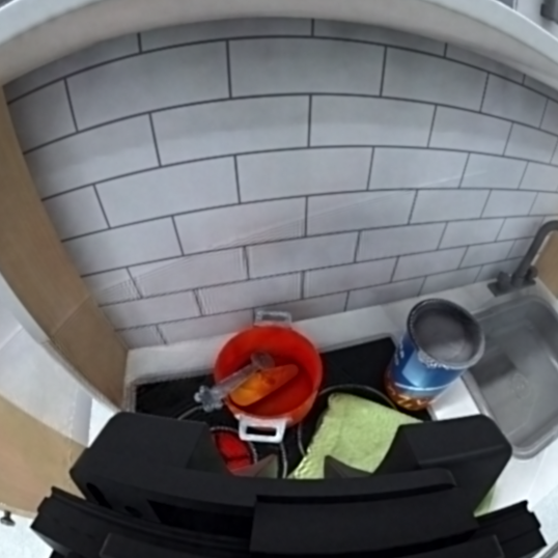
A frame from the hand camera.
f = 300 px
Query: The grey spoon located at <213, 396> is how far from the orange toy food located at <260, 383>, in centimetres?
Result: About 5.0 centimeters.
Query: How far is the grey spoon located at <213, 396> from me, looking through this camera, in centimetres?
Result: About 19.6 centimeters.
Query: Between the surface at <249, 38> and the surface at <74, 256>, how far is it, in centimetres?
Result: About 20.0 centimeters.
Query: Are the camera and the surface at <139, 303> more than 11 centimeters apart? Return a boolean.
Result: True
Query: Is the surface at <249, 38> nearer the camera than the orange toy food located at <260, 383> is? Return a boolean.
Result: True
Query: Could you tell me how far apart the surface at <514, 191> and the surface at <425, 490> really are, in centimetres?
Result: About 34.9 centimeters.
